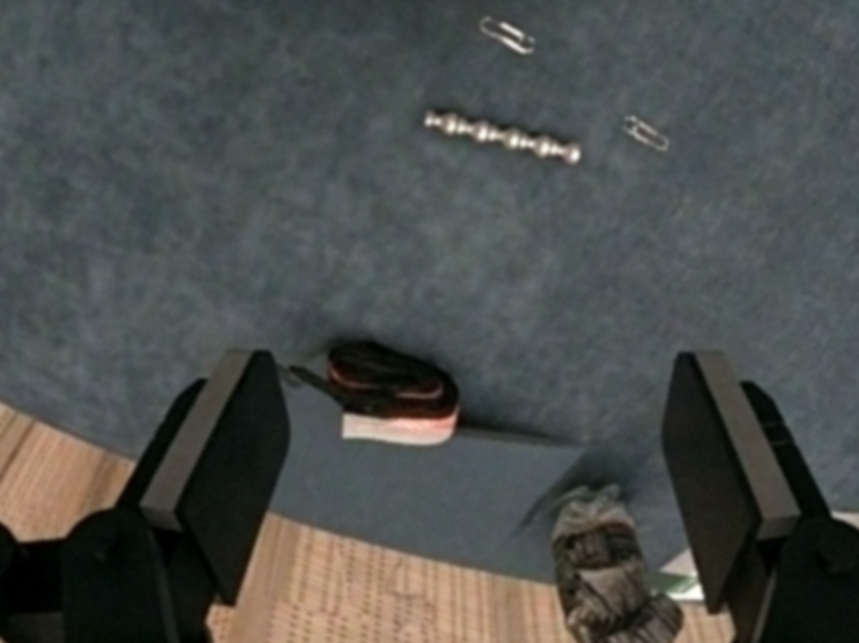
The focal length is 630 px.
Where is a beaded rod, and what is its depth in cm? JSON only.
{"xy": [509, 140], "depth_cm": 30.7}
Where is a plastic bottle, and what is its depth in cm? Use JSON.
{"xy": [565, 522], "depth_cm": 44.8}
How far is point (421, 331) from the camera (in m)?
0.377
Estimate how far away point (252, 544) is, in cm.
8.4
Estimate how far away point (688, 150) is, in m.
0.325
